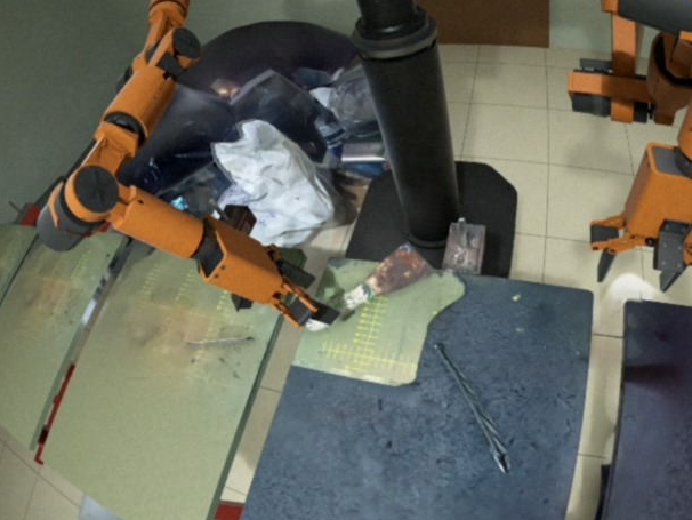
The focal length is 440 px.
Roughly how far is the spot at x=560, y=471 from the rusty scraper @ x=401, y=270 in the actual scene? 35.4 cm.
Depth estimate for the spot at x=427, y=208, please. 107.1 cm.
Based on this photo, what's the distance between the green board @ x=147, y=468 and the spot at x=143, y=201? 44.0 cm.
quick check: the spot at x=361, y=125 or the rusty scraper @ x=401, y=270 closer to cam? The rusty scraper @ x=401, y=270.
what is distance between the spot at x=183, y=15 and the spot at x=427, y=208 71.4 cm.
